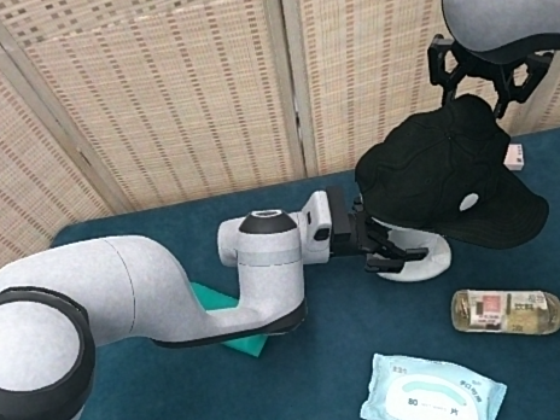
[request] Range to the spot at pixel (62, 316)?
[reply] That's 0.30 m.
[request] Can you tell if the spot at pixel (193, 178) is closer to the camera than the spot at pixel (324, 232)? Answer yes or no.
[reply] No
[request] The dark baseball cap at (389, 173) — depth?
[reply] Estimated at 0.60 m.
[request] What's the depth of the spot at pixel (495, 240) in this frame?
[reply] Approximately 0.58 m.
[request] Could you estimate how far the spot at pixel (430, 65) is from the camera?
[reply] I'd say 0.59 m.
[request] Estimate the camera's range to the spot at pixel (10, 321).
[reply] Estimated at 0.28 m.
